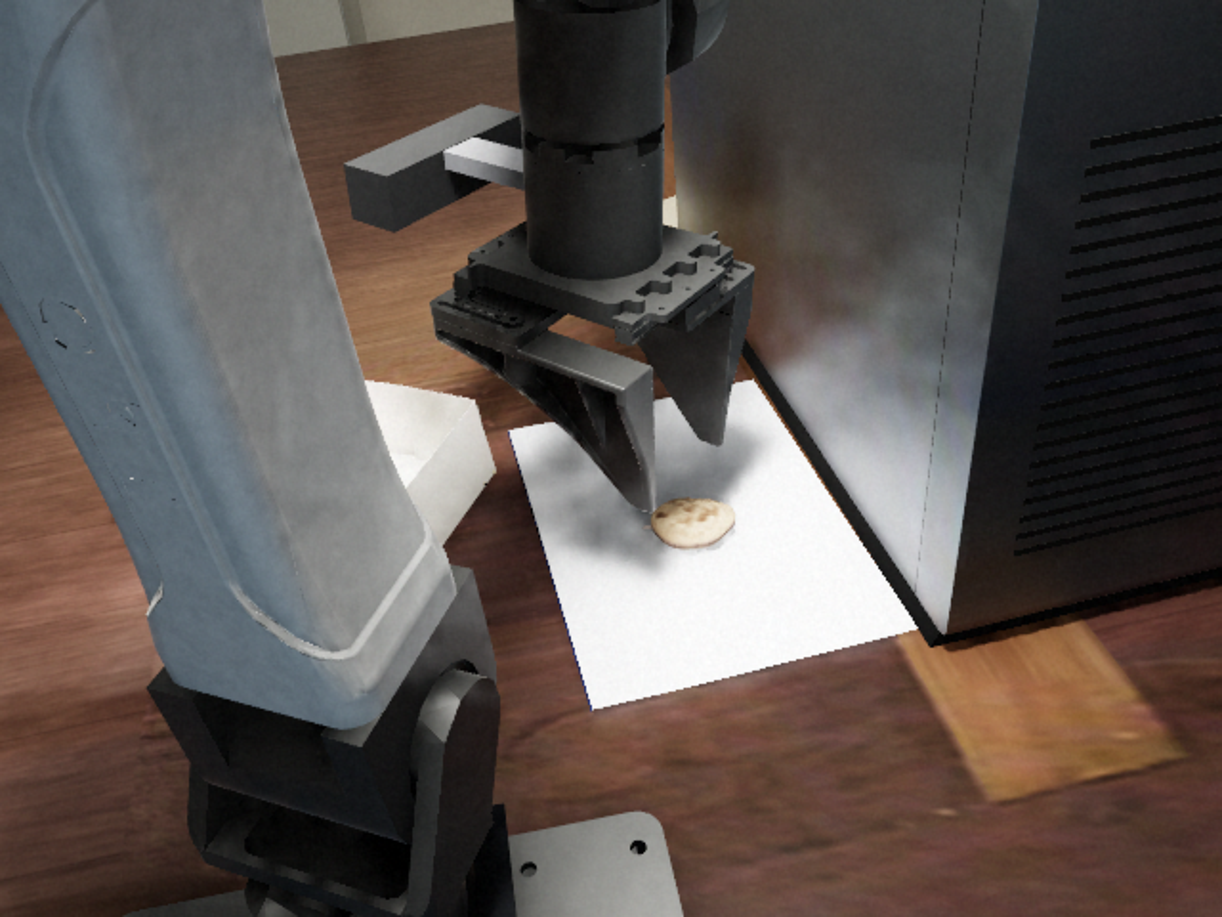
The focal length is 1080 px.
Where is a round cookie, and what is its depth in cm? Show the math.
Position in the image: (703, 522)
Endpoints: (651, 523), (735, 523)
Span in pixels = 735 - 651 = 84 px
True span ≈ 4.1 cm
Depth = focal length · true span / span in pixels = 1080 · 4.1 / 84 = 52.7 cm
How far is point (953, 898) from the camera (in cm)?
37.8
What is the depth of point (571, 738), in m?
0.448
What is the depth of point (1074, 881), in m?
0.379
